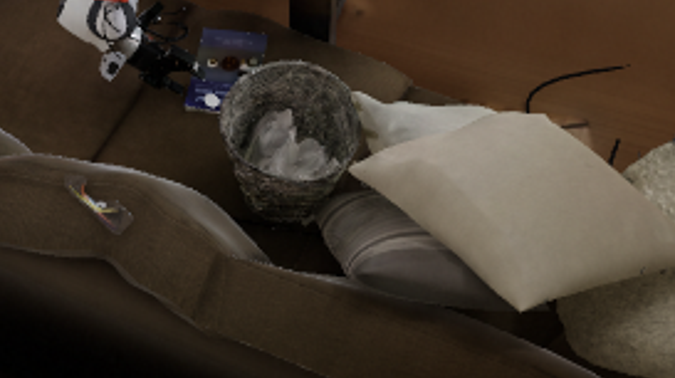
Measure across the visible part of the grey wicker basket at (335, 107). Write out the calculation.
Real size ≈ 29.9 cm
Opposite edges: (269, 64), (316, 204)
Size in pixels = √((316 - 269)² + (204 - 64)²) = 148 px
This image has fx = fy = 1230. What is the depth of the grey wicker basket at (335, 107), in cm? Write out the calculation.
Depth = focal length · real size / size in pixels = 1230 · 29.9 / 148 = 248.5 cm
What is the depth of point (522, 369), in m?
1.956
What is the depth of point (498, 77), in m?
3.349
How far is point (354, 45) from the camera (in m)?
3.417
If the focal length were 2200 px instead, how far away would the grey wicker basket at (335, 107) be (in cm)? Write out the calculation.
Depth = focal length · real size / size in pixels = 2200 · 29.9 / 148 = 444.5 cm
